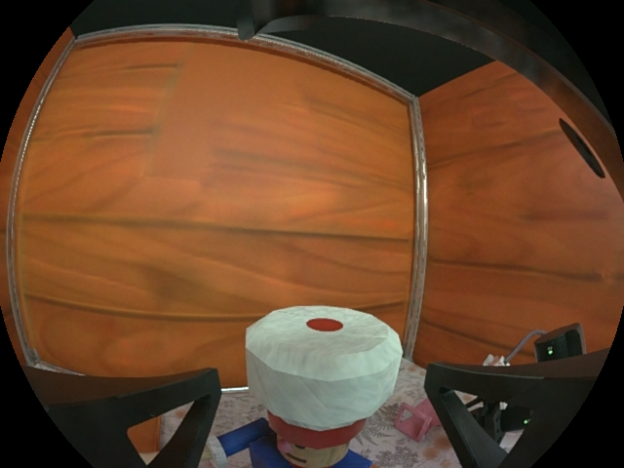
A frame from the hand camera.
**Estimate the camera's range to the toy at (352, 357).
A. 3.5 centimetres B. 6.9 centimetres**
B

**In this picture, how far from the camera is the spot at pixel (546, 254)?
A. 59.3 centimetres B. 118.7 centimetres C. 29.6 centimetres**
C

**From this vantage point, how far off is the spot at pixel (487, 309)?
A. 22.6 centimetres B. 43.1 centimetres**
B

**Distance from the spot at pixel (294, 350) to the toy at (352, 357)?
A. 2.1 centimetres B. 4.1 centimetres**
A

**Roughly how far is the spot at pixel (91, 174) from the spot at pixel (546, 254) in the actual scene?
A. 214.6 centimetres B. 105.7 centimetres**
B

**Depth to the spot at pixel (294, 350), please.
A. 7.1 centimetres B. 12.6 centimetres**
A

